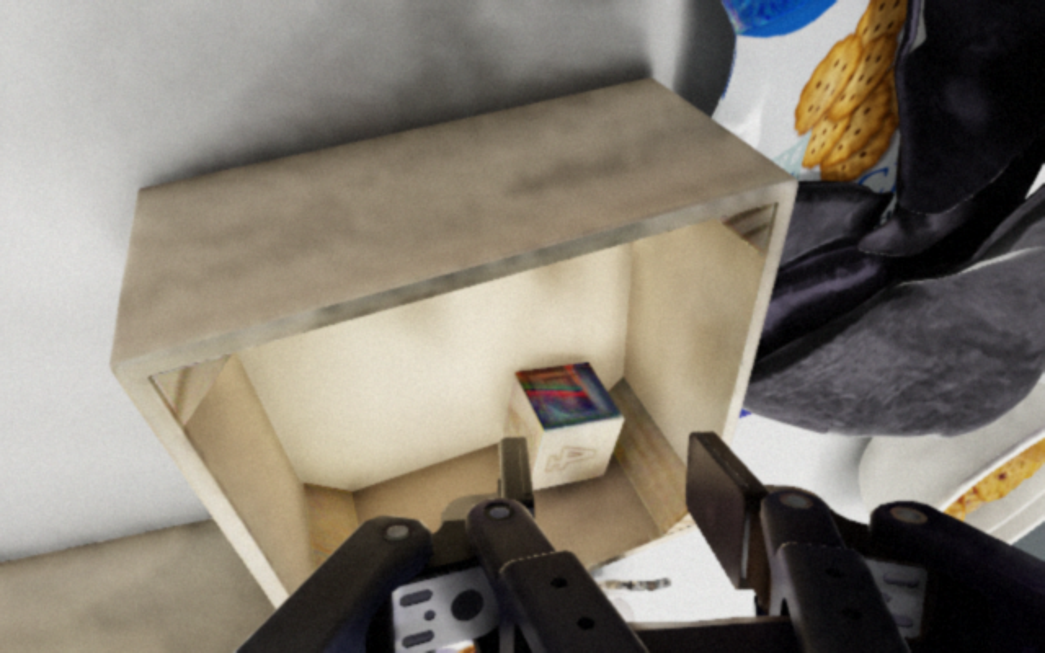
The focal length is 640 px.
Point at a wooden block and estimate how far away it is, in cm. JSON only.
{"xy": [560, 405], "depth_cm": 21.1}
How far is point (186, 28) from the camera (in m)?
0.129
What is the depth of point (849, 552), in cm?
9.8
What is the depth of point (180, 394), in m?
0.110
